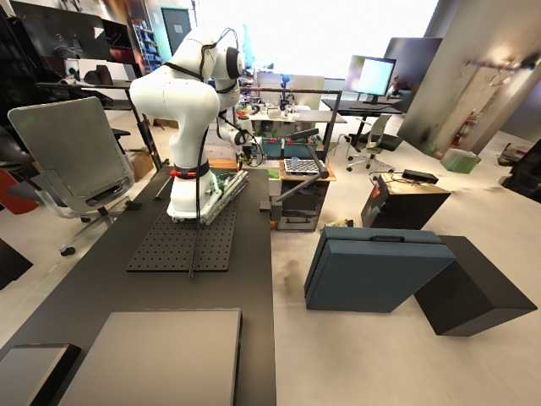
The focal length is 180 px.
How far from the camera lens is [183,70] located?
20.70 inches

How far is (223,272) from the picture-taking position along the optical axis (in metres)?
0.565

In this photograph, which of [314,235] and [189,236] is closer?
[189,236]

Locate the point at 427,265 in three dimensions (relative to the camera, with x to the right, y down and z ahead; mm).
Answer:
(691, 274, 804)

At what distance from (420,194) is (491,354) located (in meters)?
0.979

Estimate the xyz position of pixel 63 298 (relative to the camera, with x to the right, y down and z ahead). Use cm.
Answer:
(-55.4, 25.5, 48.9)

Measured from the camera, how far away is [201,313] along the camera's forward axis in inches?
16.75

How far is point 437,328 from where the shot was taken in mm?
1076

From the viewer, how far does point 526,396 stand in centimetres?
90.1

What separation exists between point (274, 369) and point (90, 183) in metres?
1.427

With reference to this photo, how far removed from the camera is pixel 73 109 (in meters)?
0.935

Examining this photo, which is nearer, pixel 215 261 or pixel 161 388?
pixel 161 388

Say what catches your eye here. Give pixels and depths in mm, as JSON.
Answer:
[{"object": "office chair", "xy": [68, 139], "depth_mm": 960}, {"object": "work chair", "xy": [377, 143], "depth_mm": 2123}, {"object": "flight case", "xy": [352, 254], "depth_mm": 769}]

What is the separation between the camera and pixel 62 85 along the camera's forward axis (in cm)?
155.3

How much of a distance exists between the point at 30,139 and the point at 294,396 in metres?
1.725

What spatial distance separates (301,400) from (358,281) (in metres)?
0.616

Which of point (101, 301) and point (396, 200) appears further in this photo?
point (396, 200)

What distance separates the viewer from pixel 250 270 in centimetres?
57.6
